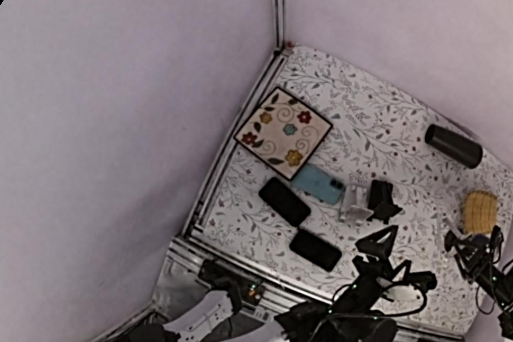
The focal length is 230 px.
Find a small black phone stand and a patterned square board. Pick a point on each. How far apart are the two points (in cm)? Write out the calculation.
Small black phone stand: at (386, 205), depth ~ 56.2 cm
Patterned square board: at (298, 135), depth ~ 66.4 cm
Gap across the image ~ 29.9 cm
Depth gap = 66.4 - 56.2 = 10.2 cm
Total distance = sqrt(gap across the image**2 + depth gap**2) = sqrt(29.9**2 + 10.2**2) = 31.6 cm
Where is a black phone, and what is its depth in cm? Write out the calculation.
Position in the image: (285, 205)
Edge pixels: (265, 184), (304, 220)
Span in pixels = sqrt((304 - 265)**2 + (220 - 184)**2) = 53 px
Real span ~ 14.8 cm
Distance from the camera = focal length * real span / span in pixels = 230 * 14.8 / 53 = 64.2 cm
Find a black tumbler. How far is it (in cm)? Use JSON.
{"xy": [466, 155], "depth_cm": 58.9}
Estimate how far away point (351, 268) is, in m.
0.650
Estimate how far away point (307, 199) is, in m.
0.663
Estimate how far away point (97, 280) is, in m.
0.337
